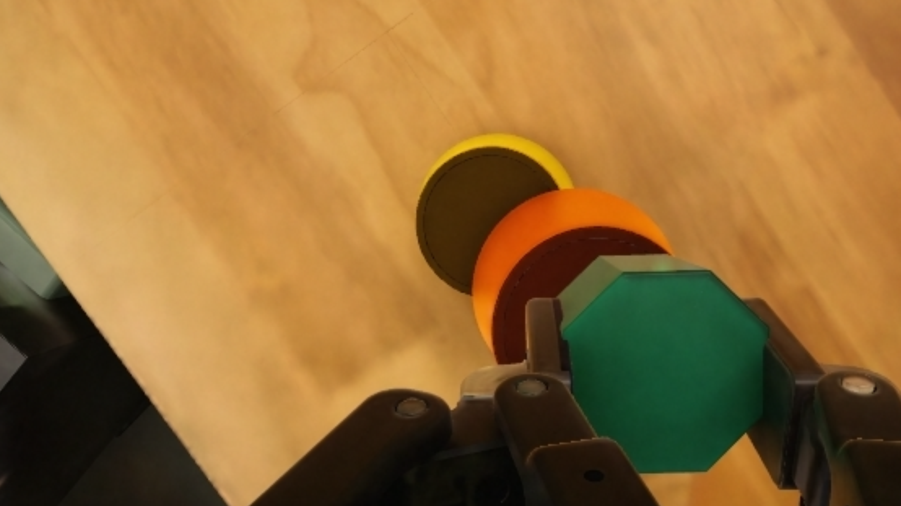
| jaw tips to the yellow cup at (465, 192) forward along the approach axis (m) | 0.14 |
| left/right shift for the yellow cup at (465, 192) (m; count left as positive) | 0.04 |
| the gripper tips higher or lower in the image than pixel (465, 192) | lower |
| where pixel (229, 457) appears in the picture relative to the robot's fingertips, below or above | below |
